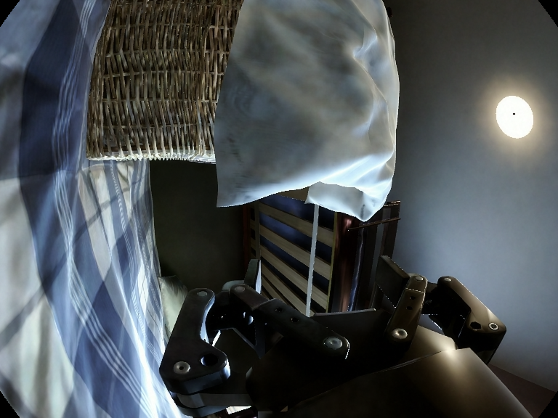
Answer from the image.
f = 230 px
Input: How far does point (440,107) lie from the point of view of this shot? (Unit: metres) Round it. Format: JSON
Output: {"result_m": 1.3}
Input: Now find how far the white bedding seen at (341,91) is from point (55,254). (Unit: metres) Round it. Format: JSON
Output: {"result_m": 0.3}
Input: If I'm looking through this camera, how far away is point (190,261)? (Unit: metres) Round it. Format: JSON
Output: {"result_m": 1.7}
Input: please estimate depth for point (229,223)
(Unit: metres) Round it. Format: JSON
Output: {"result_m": 1.8}
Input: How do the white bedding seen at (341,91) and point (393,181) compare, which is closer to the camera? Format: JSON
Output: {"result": "white bedding seen at (341,91)"}
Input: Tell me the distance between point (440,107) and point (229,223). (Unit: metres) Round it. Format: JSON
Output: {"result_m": 1.9}
